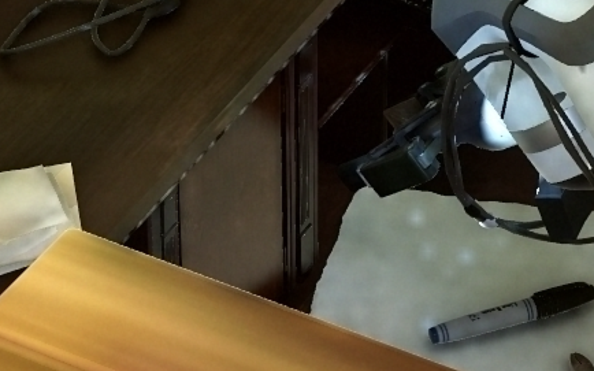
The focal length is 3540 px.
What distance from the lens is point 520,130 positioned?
2.352 metres

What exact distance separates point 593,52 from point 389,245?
66.1 cm

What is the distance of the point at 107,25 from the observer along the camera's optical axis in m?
2.607

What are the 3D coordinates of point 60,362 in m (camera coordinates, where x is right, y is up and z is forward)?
(-0.077, -0.058, 1.158)

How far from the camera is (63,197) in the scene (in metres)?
2.440

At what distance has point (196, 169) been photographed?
253.6cm

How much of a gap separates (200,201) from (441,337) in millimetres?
251

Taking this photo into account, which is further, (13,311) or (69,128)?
(69,128)

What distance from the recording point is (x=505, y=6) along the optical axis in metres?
2.260

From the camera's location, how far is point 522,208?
111.71 inches

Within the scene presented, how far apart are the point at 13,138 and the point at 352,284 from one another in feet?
1.230

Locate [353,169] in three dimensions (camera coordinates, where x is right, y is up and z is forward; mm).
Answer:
(42, 12, 2587)

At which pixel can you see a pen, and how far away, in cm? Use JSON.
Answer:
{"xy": [456, 329], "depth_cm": 270.1}

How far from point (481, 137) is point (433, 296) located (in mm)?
271

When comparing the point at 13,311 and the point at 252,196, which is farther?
the point at 252,196

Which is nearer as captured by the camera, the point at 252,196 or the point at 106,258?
the point at 106,258

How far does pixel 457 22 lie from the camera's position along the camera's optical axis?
2.320m

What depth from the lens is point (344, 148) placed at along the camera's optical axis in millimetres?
2863
